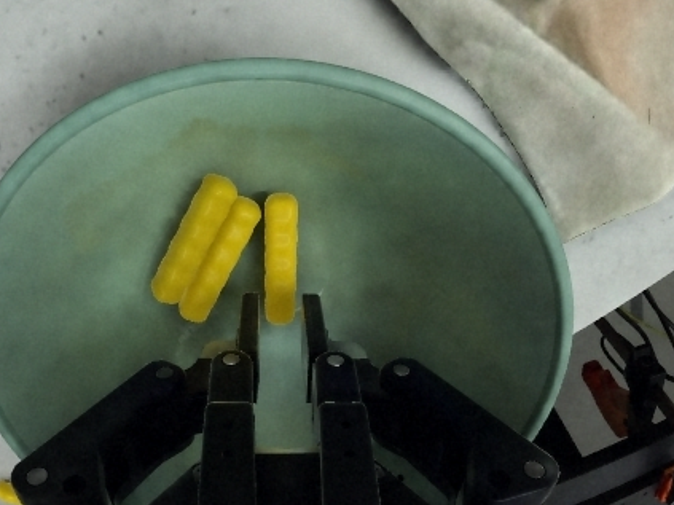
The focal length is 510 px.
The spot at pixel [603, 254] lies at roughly 220 mm from the camera.
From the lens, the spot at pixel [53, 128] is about 87 mm away.
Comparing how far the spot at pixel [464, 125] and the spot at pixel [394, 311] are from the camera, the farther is the spot at pixel [394, 311].
